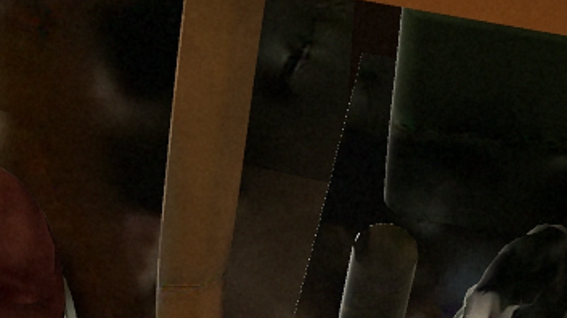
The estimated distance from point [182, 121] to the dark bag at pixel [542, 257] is 34 cm.
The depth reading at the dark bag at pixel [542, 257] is 238 cm.
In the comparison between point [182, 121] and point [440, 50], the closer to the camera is point [182, 121].
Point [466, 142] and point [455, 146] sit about 1 cm from each other.
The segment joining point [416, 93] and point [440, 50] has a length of 5 cm.
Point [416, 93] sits 253 cm from the camera.
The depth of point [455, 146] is 257 cm.
